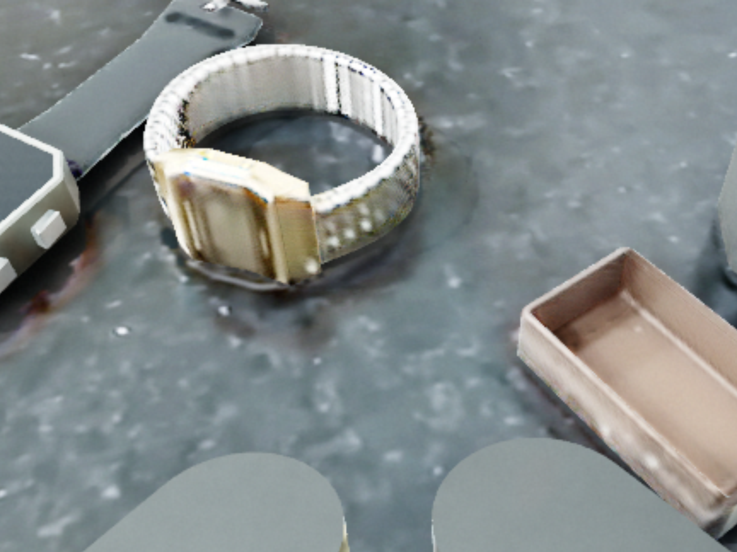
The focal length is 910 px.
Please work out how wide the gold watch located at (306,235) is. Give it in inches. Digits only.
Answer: 2.3
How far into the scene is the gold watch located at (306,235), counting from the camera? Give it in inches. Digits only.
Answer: 7.2
